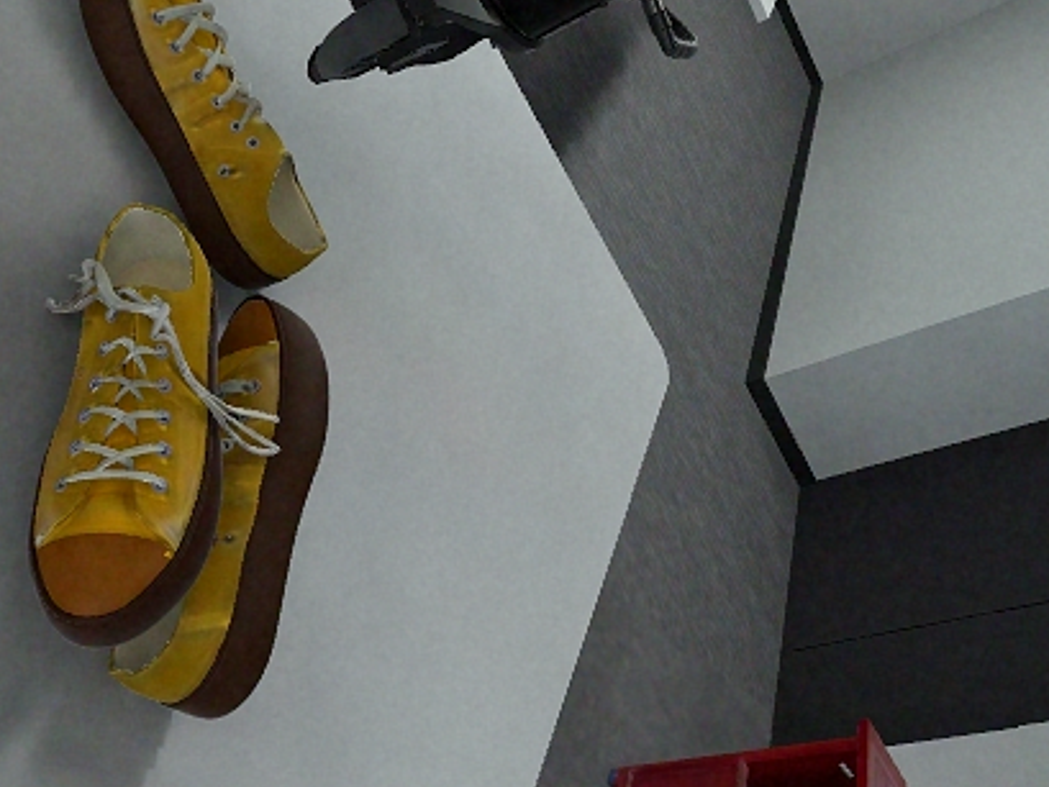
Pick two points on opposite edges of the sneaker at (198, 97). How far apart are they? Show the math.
True span: about 6.8 cm
Endpoints: (138, 130), (235, 79)
Apparent span = sqrt((235 - 138)^2 + (130 - 79)^2) = 110 px
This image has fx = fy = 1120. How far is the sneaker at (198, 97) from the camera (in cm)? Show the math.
Depth = focal length * true span / apparent span = 1120 * 6.8 / 110 = 69.2 cm
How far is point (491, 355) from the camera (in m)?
0.978
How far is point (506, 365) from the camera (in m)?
0.996
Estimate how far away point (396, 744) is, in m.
0.728
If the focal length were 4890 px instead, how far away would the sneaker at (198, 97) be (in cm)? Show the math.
Depth = focal length * true span / apparent span = 4890 * 6.8 / 110 = 302.3 cm
